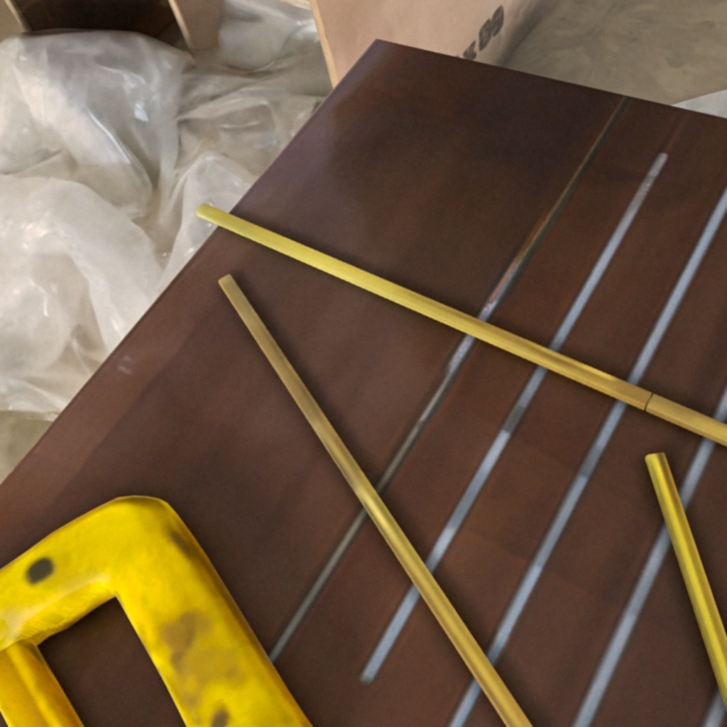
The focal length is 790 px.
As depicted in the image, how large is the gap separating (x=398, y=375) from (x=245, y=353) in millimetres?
73

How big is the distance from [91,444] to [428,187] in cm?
20.1

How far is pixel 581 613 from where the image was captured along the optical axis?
27.2 centimetres

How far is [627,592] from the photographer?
273 mm

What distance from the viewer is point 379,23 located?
1.309 m

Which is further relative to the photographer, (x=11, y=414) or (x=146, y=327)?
(x=11, y=414)

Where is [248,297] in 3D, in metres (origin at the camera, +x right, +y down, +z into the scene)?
(-0.055, -0.032, 0.378)

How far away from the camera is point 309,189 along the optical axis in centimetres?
40.9

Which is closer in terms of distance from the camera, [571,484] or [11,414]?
[571,484]

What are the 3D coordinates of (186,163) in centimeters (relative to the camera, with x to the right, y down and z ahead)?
(-33.8, -38.2, 151.0)

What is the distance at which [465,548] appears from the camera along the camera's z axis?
292mm

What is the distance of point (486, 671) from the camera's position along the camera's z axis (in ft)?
0.865

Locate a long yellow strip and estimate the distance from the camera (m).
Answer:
(697, 424), 0.295 m

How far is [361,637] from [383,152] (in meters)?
0.246

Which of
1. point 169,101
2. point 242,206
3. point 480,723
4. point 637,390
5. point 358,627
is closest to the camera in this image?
point 480,723

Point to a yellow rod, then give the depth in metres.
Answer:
[444, 605], 0.278 metres

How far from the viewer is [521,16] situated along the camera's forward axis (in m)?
1.715

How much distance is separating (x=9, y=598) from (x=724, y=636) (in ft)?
0.815

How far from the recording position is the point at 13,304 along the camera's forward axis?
1.346 metres
